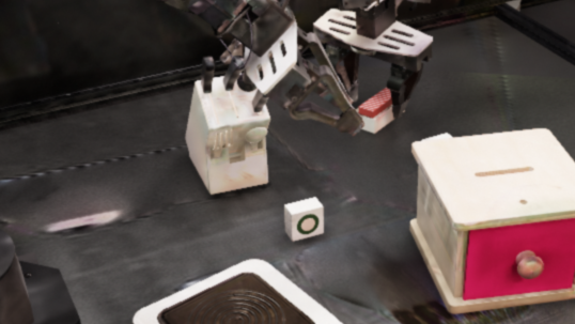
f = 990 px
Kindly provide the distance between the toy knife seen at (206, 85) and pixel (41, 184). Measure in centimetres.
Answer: 25.2 cm.
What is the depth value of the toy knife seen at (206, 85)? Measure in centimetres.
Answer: 108.5 cm.
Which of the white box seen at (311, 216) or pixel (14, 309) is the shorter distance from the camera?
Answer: Pixel (14, 309).
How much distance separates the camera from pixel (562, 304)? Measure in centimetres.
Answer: 97.6 cm.
